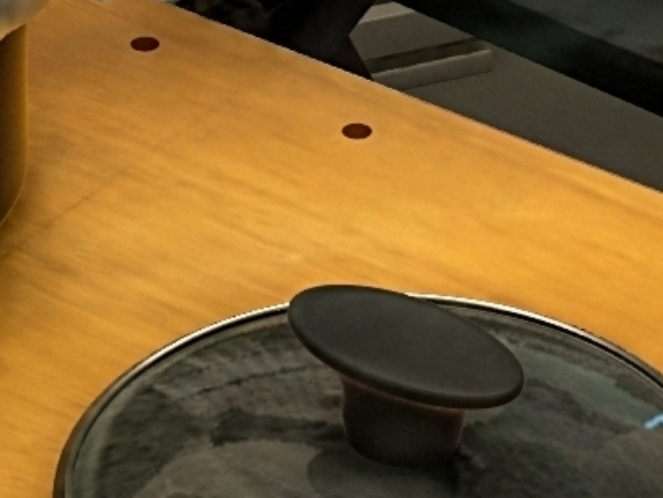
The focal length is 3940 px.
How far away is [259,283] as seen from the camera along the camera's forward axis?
1.074 m

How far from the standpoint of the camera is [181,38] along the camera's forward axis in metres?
1.183

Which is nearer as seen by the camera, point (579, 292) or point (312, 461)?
point (312, 461)

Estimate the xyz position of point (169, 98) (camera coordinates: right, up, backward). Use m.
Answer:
(-0.047, 0.044, -1.154)

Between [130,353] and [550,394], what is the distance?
0.123m

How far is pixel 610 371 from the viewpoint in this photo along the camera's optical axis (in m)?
1.009

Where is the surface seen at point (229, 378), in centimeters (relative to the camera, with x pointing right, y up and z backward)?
(-2.6, -3.3, -99.6)

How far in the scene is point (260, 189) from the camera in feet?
3.654

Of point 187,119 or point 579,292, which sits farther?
point 187,119

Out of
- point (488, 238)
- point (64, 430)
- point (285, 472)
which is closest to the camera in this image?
point (285, 472)

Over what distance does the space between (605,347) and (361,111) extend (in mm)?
154

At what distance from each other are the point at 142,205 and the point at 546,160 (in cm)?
11.8

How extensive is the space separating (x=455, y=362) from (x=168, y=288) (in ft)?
0.498

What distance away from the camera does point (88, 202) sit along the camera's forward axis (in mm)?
1107

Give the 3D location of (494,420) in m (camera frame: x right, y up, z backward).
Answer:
(0.040, -0.042, -0.973)

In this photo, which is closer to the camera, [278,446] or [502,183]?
[278,446]

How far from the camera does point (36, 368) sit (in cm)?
104.1

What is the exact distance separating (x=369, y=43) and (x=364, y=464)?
1588 millimetres

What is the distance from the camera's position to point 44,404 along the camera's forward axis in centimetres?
102.7

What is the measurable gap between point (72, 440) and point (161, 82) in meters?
0.199

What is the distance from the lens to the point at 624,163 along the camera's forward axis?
2.495m

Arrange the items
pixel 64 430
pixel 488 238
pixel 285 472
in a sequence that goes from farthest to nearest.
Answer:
pixel 488 238 → pixel 64 430 → pixel 285 472

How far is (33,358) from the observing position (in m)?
1.044
